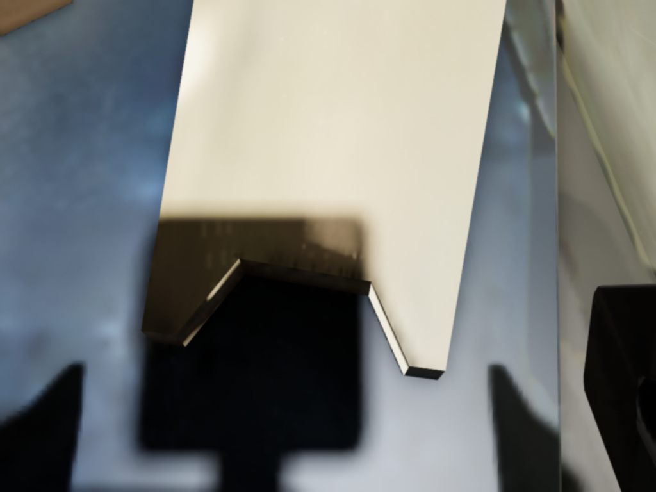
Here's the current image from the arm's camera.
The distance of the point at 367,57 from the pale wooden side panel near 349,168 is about 2.7 cm.
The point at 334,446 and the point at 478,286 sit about 4.4 cm from each other.
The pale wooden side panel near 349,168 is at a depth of 14.2 cm.
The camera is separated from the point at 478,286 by 14.4 cm.
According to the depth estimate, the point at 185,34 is 16.6 cm from the camera.
